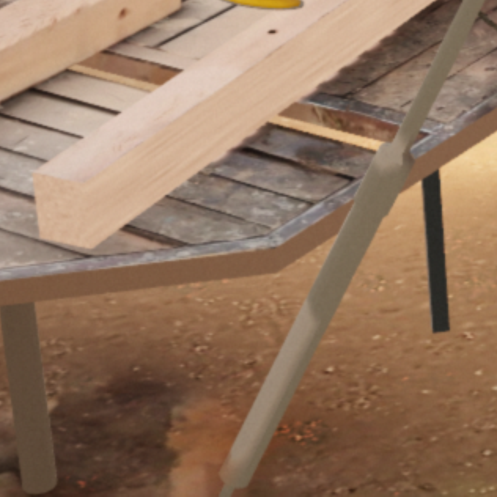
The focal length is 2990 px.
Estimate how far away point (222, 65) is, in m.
3.485
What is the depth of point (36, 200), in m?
3.250
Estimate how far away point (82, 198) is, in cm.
321.8
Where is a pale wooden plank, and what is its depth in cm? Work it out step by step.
Position in the image: (220, 96)
Opposite edges: (203, 56), (256, 130)
Apparent size = sqrt((256 - 203)^2 + (130 - 56)^2) = 91 px
True size ≈ 10.6 cm
Depth = focal length * true size / apparent size = 2990 * 10.6 / 91 = 348.3 cm
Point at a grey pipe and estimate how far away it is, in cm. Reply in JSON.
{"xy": [258, 428], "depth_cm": 315.8}
